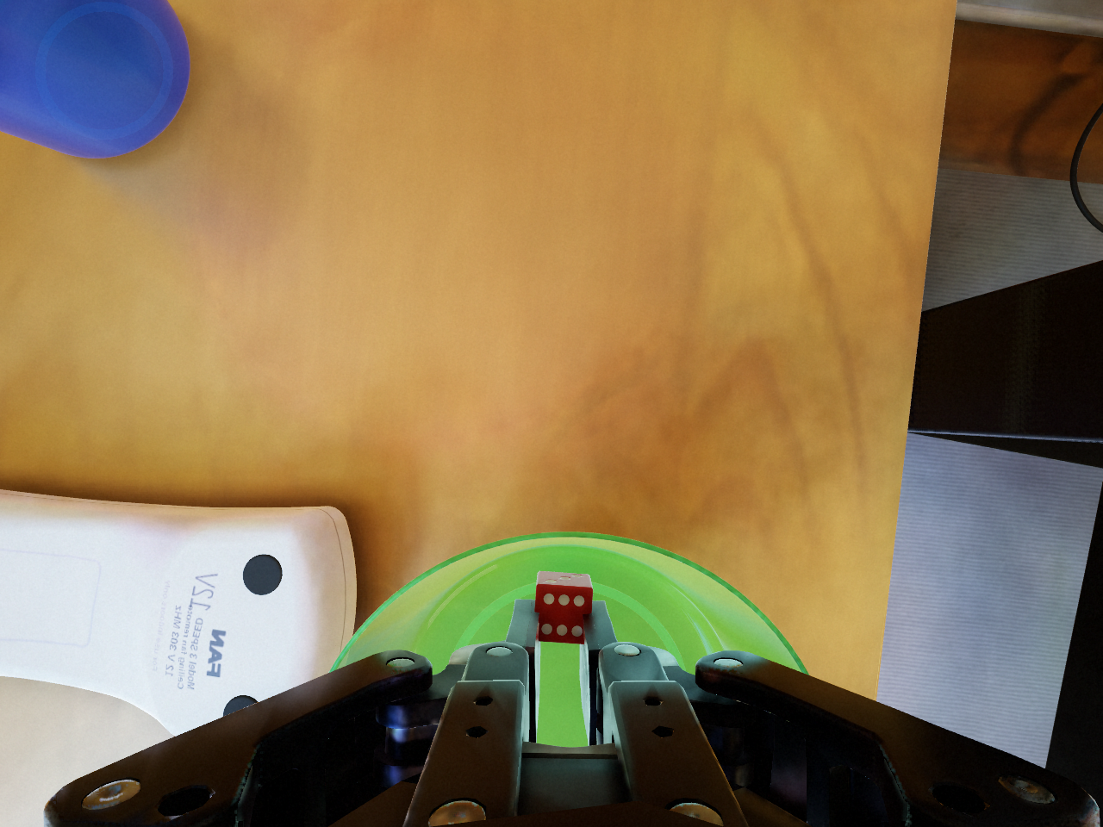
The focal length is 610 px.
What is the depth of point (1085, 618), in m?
0.294
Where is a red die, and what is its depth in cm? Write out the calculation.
Location: (563, 615)
Edges: (560, 642), (565, 573)
Size in pixels = sqrt((565 - 560)^2 + (642 - 573)^2) = 69 px
Actual size ≈ 1.8 cm
Depth = focal length * actual size / size in pixels = 610 * 1.8 / 69 = 15.9 cm
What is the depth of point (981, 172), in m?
0.939
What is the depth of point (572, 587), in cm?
15.4
